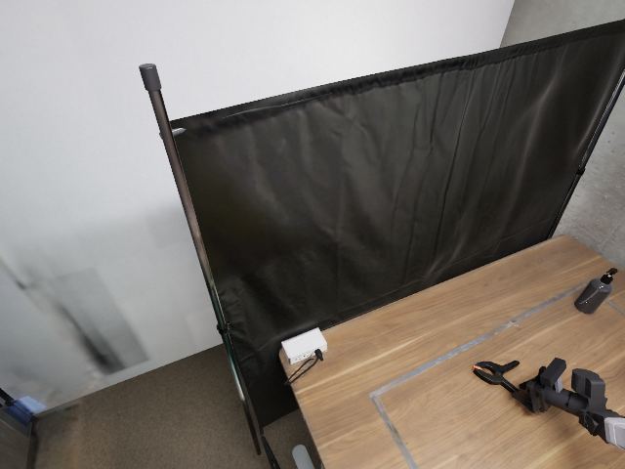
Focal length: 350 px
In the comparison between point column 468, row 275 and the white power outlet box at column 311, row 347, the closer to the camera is the white power outlet box at column 311, row 347.
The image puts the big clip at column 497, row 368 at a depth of 113.2 centimetres.
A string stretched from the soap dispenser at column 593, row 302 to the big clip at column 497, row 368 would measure 48.8 centimetres.
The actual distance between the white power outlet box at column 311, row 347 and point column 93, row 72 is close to 112.7 centimetres.
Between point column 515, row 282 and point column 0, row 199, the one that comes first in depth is point column 0, row 199.
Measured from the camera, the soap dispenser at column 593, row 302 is 127.6 centimetres away.
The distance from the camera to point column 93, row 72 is 110.1 centimetres.
